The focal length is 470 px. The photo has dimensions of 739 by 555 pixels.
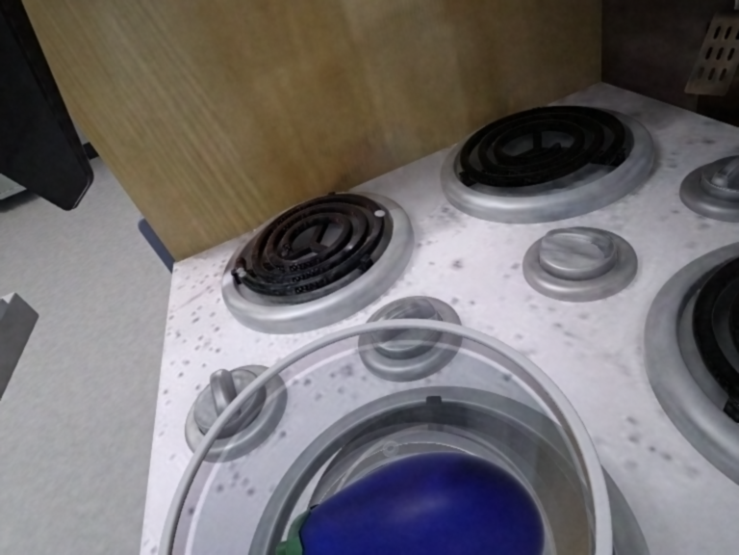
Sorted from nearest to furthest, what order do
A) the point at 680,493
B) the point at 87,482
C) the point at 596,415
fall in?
the point at 680,493
the point at 596,415
the point at 87,482

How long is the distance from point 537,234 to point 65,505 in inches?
45.91

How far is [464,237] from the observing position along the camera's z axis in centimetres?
29.0

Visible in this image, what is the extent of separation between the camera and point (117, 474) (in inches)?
40.39

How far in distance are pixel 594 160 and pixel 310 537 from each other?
0.27m

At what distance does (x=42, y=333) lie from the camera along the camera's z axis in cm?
158.0

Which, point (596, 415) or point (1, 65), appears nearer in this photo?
point (1, 65)

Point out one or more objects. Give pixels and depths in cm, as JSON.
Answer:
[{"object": "hanging slotted turner", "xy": [723, 16], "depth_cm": 25.7}, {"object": "stove knob", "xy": [562, 247], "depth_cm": 23.6}]

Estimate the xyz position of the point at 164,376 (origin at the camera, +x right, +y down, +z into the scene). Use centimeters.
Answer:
(-12.1, 5.8, 27.7)

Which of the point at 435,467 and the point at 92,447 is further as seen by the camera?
the point at 92,447

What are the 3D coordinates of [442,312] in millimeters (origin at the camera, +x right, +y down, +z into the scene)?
(37, 18, 239)

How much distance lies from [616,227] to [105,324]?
160.0 cm

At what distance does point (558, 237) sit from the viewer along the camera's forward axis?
23.5 centimetres

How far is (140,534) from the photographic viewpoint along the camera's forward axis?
899 millimetres

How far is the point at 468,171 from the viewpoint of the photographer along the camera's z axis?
31.2 centimetres

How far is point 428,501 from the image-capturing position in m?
0.12

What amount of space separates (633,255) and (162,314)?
1.45 metres

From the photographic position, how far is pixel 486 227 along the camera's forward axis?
0.29 metres
